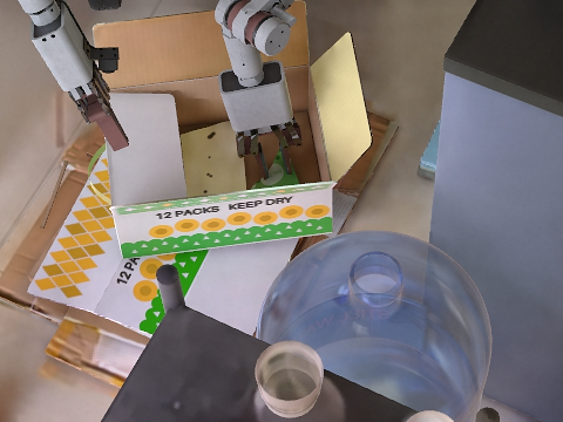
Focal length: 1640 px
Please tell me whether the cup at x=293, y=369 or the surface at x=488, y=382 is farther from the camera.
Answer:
the surface at x=488, y=382
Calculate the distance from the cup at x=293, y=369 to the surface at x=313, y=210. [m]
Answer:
0.49 m
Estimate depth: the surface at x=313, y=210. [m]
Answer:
2.23 m
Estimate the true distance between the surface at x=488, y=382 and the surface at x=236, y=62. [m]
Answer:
0.54 m
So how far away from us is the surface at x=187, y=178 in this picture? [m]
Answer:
2.31 m
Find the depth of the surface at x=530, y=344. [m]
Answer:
2.04 m
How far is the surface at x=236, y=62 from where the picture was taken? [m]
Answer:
2.11 m
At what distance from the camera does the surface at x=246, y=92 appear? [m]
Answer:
2.15 m
